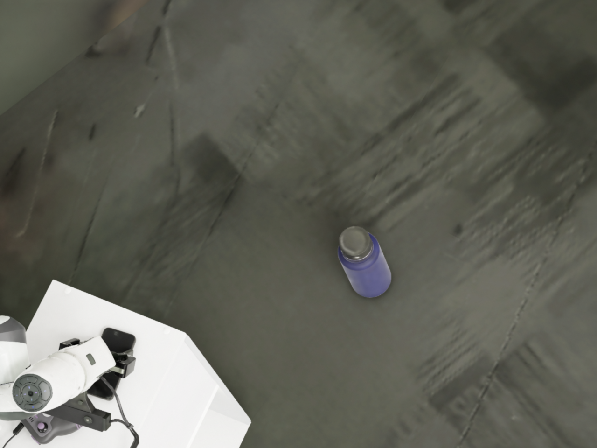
(1) From where this photo was taken, how far away is the blue bottle at pixel (371, 277)? I need it in meters.
Solution: The blue bottle at pixel (371, 277) has a depth from the camera of 4.51 m.
(2) How far back from the lens is the spot at (211, 377)? I need it in meters.
Solution: The spot at (211, 377) sits 4.24 m from the camera.
(3) If I'm looking through this camera, how far away is the spot at (133, 388)? I need it in meters.
Solution: Looking through the camera, the spot at (133, 388) is about 3.99 m away.
(4) In the actual world, the blue bottle at pixel (371, 277) is how far from the spot at (154, 418)? I need it in meters.
Solution: From the blue bottle at pixel (371, 277) to the spot at (154, 418) it is 0.70 m.
(5) Say the depth of the spot at (154, 418). I need it in meters.
Solution: The range from the camera to the spot at (154, 418) is 4.02 m.
(6) How far does the spot at (45, 419) lie from the point of view of this shot? I need it in meters.
Solution: The camera sees the spot at (45, 419) at a depth of 3.96 m.
(7) I want to know how far the spot at (159, 430) is from the camera. I need it in meters.
Solution: The camera sees the spot at (159, 430) at a depth of 4.07 m.
(8) How distant is the spot at (82, 434) from the spot at (133, 388)? I need it in meters.
Solution: The distance from the spot at (133, 388) to the spot at (82, 434) is 0.13 m.
